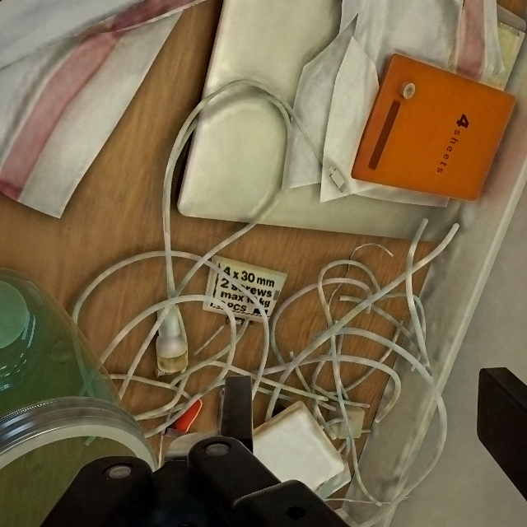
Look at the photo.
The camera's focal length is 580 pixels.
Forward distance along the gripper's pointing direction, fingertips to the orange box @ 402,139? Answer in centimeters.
about 32 cm
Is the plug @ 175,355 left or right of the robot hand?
left
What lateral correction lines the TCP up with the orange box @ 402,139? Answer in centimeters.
9 cm right
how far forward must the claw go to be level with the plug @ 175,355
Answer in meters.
about 0.24 m
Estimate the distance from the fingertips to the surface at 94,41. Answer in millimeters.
about 242 mm
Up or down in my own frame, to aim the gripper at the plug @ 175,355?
down
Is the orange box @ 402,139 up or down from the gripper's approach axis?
up
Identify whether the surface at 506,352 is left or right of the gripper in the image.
right
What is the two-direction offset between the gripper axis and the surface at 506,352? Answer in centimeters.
21 cm right / 13 cm down
